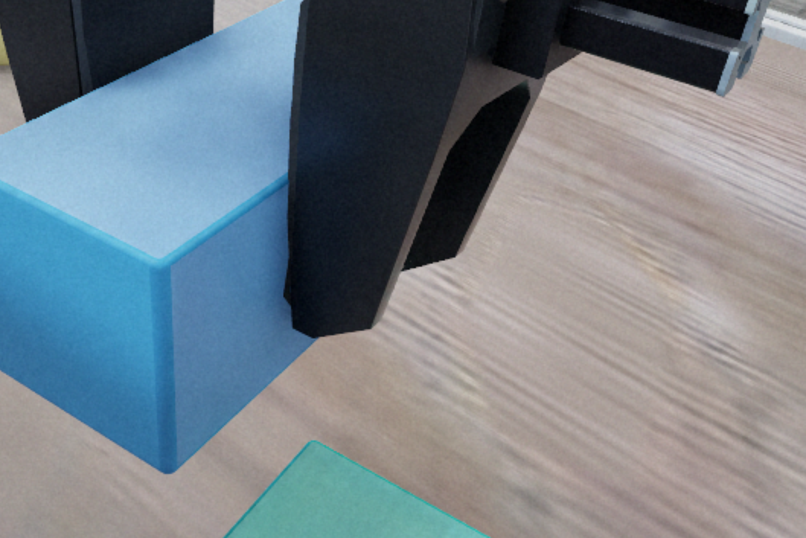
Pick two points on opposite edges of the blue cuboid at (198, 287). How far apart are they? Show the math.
Physical span ≈ 3.9 cm
Endpoints: (103, 85), (252, 399)
Span in the image = sqrt((252 - 103)^2 + (399 - 85)^2) = 348 px
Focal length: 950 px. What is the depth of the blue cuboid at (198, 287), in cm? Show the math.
Distance = focal length * physical span / span in the image = 950 * 3.9 / 348 = 10.6 cm
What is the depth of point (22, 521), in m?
0.19
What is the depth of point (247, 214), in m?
0.09
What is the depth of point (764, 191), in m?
0.31
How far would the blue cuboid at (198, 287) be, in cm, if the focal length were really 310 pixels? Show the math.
Distance = focal length * physical span / span in the image = 310 * 3.9 / 348 = 3.5 cm
